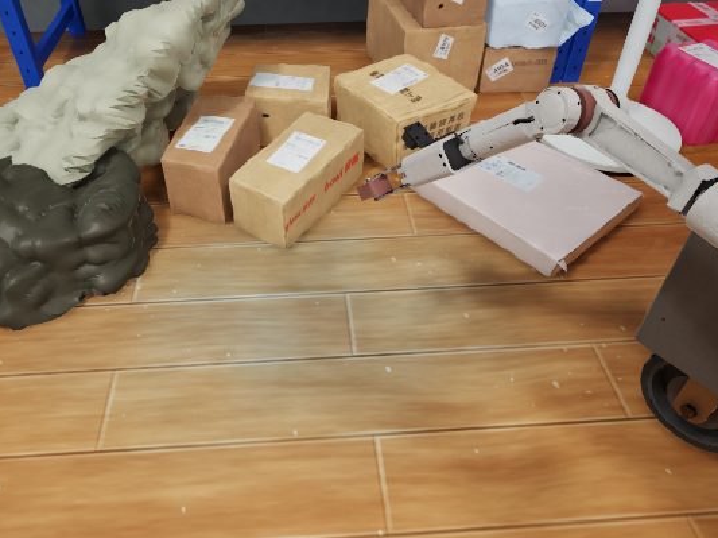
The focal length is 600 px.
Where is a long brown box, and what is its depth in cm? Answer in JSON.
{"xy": [274, 202], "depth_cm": 114.0}
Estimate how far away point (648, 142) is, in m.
0.548
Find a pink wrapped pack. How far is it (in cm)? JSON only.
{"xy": [690, 95], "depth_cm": 142.9}
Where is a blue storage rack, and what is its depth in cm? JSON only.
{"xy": [33, 73], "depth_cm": 160.7}
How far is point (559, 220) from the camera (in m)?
1.170
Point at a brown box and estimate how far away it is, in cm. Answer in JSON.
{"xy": [210, 127], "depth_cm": 129.5}
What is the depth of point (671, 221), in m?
1.271
